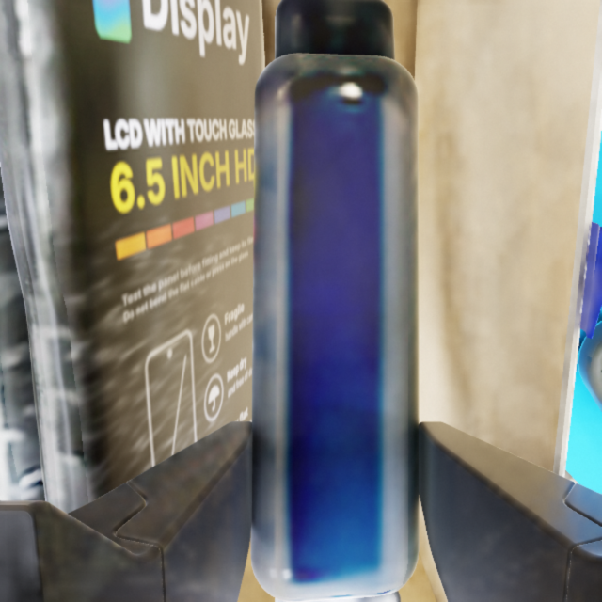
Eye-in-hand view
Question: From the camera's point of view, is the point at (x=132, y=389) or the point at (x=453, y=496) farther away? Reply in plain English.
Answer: For the point at (x=453, y=496) versus the point at (x=132, y=389), the deeper object is the point at (x=132, y=389).

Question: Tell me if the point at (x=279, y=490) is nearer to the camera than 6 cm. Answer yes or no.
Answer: no

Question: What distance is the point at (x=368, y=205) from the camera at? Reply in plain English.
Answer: The point at (x=368, y=205) is at a depth of 10.5 cm.

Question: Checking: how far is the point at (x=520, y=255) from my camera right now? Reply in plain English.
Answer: The estimated depth of the point at (x=520, y=255) from the camera is 9.9 cm.

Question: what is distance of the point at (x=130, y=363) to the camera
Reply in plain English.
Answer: The range from the camera to the point at (x=130, y=363) is 10.8 cm.

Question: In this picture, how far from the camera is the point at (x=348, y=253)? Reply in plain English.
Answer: The point at (x=348, y=253) has a depth from the camera of 10.4 cm.

